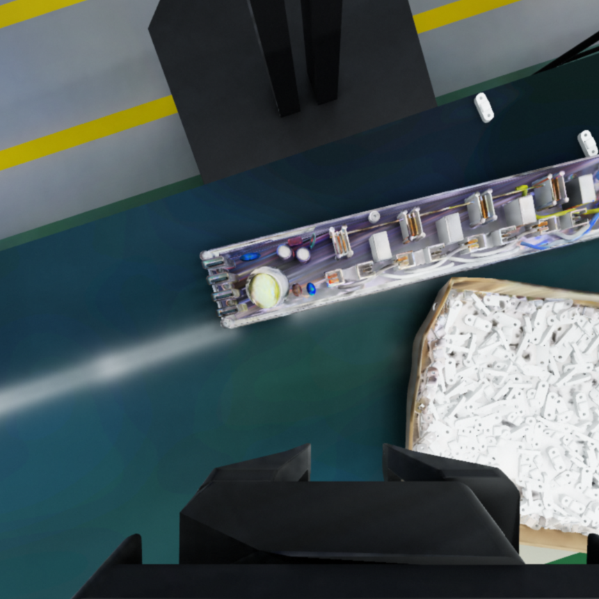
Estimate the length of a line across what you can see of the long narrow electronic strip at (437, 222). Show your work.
Real size ≈ 6.1 cm
Opposite edges: (431, 195), (450, 274)
Apparent size = √((450 - 431)² + (274 - 195)²) = 81 px
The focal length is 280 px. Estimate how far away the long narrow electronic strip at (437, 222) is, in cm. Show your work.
Distance = focal length × real size / apparent size = 280 × 6.1 / 81 = 21.1 cm
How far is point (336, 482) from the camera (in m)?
0.071
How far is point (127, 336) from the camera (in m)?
0.226
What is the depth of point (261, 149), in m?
0.688
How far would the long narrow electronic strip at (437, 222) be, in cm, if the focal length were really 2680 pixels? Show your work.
Distance = focal length × real size / apparent size = 2680 × 6.1 / 81 = 201.8 cm
